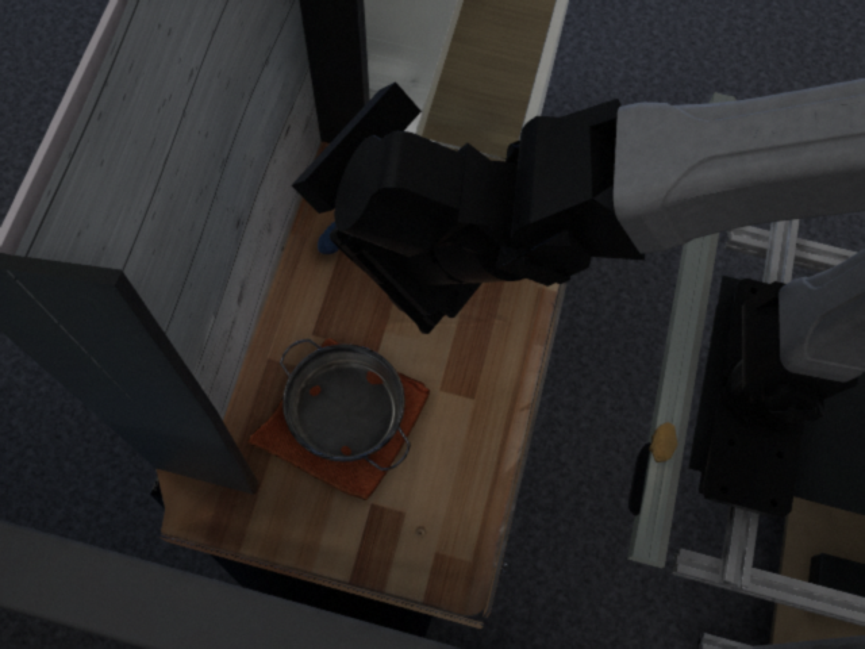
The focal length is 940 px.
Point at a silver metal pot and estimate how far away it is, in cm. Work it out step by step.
Location: (307, 419)
Edges: (282, 398), (404, 411)
Span in the image = √((404 − 282)² + (411 − 398)²) = 123 px
Physical span ≈ 9.8 cm
Depth = focal length × physical span ÷ span in the image = 940 × 9.8 ÷ 123 = 74.9 cm
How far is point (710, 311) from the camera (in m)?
1.487
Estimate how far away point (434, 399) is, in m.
0.800
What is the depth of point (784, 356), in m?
0.636
